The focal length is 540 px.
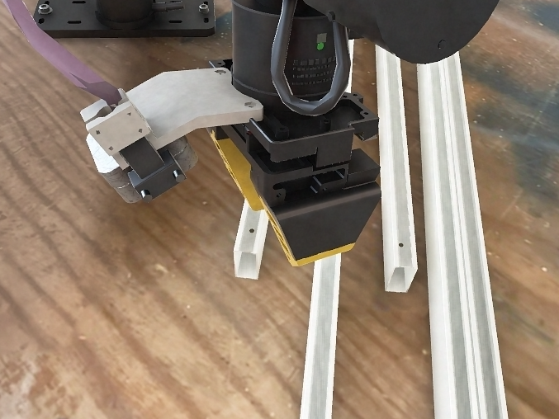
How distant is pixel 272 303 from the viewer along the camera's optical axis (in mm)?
430

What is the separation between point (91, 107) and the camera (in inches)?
8.94

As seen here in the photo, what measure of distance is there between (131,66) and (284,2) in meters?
0.412

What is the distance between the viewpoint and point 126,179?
0.255 m

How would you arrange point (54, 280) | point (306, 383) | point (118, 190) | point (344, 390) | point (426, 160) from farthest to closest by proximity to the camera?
point (426, 160), point (54, 280), point (344, 390), point (306, 383), point (118, 190)

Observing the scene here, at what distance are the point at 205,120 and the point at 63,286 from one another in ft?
0.838

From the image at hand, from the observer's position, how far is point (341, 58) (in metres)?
0.210

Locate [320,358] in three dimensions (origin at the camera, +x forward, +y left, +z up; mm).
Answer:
(374, -29, -103)

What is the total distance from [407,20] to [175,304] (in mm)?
318

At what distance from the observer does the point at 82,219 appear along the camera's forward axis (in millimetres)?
473

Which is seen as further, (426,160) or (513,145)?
(513,145)

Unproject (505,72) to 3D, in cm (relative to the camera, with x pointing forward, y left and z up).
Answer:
(61.7, -27.1, 16.4)

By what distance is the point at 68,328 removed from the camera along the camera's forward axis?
16.31 inches

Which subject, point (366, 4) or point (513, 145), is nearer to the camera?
point (366, 4)

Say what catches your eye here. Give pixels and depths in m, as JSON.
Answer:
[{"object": "white molding strip", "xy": [255, 238], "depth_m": 0.418}]

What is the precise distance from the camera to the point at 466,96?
1.930 ft

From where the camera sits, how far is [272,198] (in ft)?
0.819

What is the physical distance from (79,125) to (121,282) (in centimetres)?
18.7
